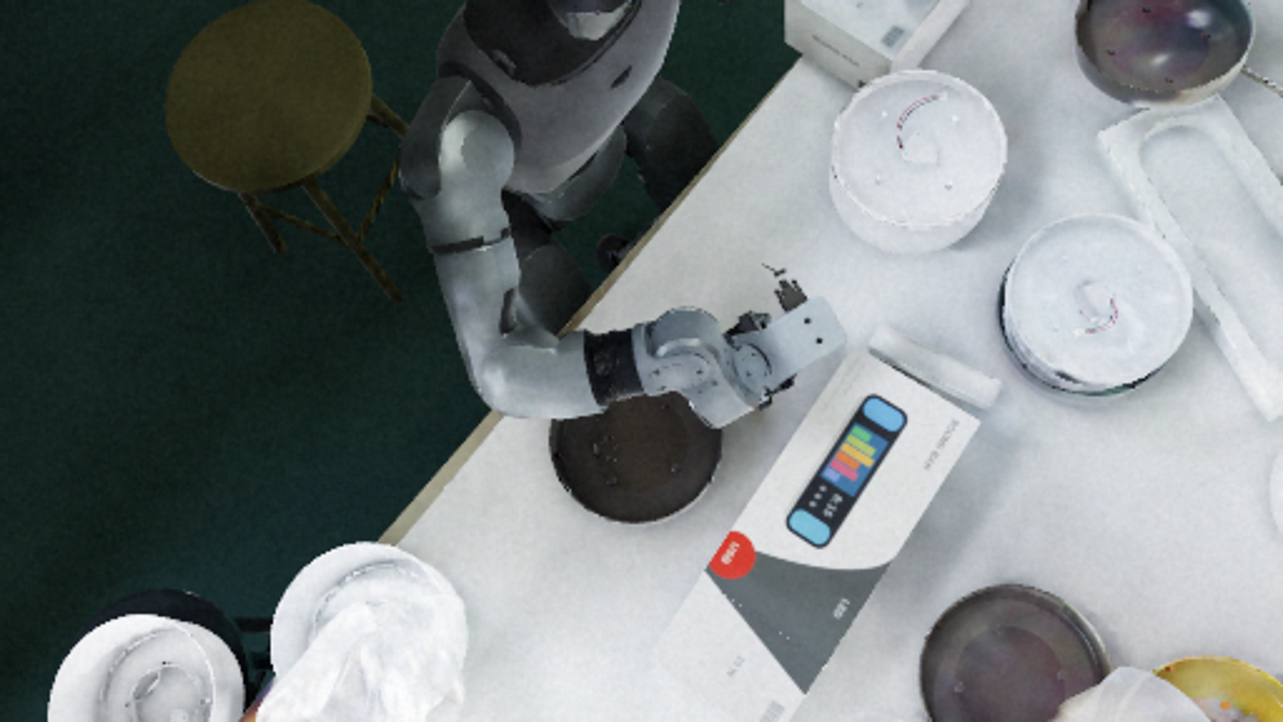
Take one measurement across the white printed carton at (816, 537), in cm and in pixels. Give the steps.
True span ≈ 34.8 cm
Endpoints: (709, 702), (918, 383)
Span in the image = √((918 - 709)² + (702 - 383)²) = 381 px
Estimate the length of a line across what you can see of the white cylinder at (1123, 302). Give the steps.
True span ≈ 17.3 cm
Endpoints: (1005, 302), (1192, 302)
Span in the image = 1192 - 1005 = 187 px
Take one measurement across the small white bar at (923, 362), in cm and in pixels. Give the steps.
True span ≈ 13.4 cm
Endpoints: (872, 337), (996, 398)
Span in the image = √((996 - 872)² + (398 - 337)²) = 138 px
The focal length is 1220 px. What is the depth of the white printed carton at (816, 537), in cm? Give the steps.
Depth = focal length · true span / span in the image = 1220 · 34.8 / 381 = 111.4 cm
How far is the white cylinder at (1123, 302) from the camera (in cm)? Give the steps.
Depth = focal length · true span / span in the image = 1220 · 17.3 / 187 = 112.9 cm
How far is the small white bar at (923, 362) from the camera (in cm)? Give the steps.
Depth = focal length · true span / span in the image = 1220 · 13.4 / 138 = 118.5 cm
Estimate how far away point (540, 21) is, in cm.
93.7
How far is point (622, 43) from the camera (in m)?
0.983
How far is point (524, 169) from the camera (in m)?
1.058
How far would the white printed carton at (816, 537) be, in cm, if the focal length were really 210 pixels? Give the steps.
Depth = focal length · true span / span in the image = 210 · 34.8 / 381 = 19.2 cm
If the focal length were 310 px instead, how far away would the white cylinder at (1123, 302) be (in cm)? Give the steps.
Depth = focal length · true span / span in the image = 310 · 17.3 / 187 = 28.7 cm
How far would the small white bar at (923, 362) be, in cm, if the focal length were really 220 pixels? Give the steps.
Depth = focal length · true span / span in the image = 220 · 13.4 / 138 = 21.4 cm
